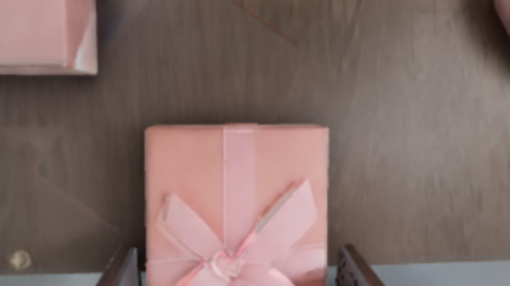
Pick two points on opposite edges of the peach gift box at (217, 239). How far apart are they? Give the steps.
True size ~ 7.0 cm
Edges: (146, 239), (327, 239)
Size in the image = 327 - 146 = 181 px
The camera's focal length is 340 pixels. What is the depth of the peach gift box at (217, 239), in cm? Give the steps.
Distance = focal length * true size / size in the image = 340 * 7.0 / 181 = 13.1 cm
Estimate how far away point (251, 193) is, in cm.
13.1
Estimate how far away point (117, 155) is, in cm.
15.6
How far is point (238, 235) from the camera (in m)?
0.13
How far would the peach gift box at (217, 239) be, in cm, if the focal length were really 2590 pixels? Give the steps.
Distance = focal length * true size / size in the image = 2590 * 7.0 / 181 = 100.2 cm
